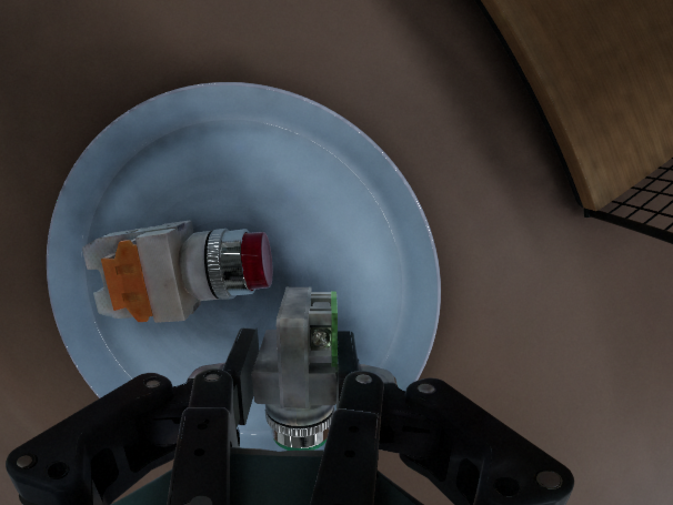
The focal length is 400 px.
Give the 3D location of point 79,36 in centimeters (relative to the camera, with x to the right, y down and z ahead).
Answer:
(-12.8, -11.0, 14.9)

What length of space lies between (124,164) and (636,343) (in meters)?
0.302

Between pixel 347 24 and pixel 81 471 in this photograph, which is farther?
pixel 347 24

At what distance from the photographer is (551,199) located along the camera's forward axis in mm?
173

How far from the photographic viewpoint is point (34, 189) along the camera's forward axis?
0.548 ft

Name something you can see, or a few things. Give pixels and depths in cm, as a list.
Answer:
- push button switch (292, 370): 13.0 cm
- wooden wire shelf (634, 70): 13.6 cm

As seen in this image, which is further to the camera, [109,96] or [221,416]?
[109,96]

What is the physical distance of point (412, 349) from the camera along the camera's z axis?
6.84 inches

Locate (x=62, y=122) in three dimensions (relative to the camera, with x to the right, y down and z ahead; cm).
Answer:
(-13.7, -6.7, 15.9)

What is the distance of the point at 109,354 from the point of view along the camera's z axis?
0.183 metres

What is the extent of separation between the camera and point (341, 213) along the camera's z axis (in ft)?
0.553

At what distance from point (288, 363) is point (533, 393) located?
0.506 ft

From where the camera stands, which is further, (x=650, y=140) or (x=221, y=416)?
(x=650, y=140)

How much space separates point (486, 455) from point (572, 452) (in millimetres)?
205

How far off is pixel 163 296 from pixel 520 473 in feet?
0.443

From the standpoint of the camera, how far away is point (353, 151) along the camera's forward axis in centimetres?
15.5

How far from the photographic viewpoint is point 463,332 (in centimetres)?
18.9

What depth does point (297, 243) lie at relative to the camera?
0.171 metres
